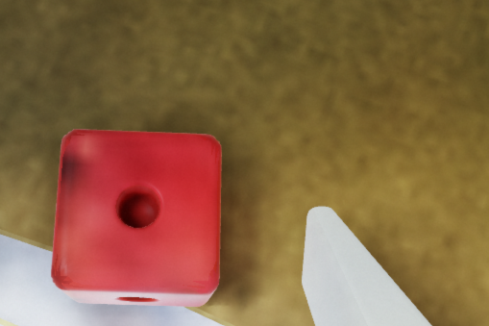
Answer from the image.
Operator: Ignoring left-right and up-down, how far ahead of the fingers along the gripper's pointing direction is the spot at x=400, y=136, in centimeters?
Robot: Roughly 5.1cm.
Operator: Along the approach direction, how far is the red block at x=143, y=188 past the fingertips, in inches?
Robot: Roughly 0.3in.
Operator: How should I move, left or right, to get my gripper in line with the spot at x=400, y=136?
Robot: Right.
